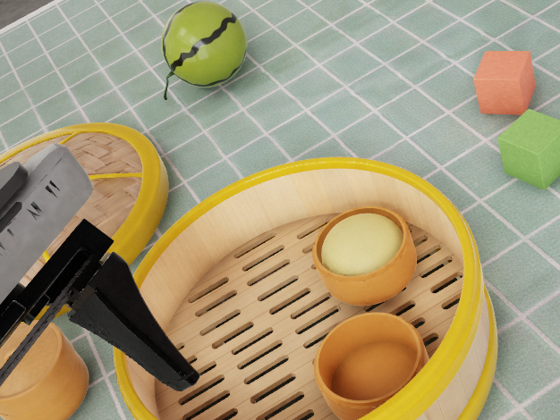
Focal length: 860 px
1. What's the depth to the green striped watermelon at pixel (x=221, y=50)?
~29.1in.
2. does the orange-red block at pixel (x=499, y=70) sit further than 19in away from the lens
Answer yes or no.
Yes.
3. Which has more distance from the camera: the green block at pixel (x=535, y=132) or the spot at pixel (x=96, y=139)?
The spot at pixel (x=96, y=139).
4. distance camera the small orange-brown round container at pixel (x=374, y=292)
~20.2in.
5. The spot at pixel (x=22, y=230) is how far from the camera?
~13.2in.
